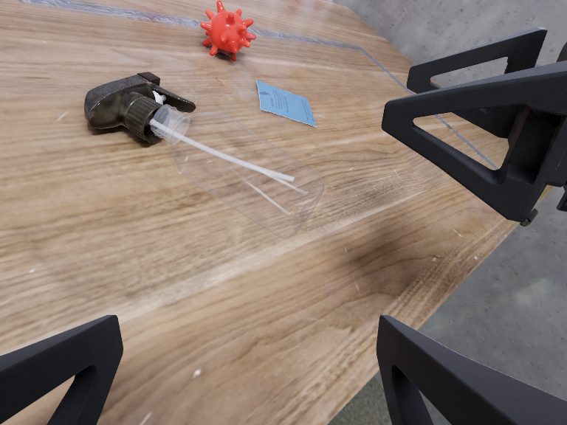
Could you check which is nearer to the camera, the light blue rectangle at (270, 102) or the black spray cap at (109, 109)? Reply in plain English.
The light blue rectangle at (270, 102) and the black spray cap at (109, 109) differ in depth, and the closer of them is the black spray cap.
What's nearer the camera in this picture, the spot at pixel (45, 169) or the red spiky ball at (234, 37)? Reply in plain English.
Looking at the spot at pixel (45, 169) and the red spiky ball at (234, 37), what sits nearer the lens is the spot at pixel (45, 169).
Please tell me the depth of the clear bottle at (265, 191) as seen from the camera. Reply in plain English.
In this image, the depth of the clear bottle at (265, 191) is roughly 24.8 centimetres.
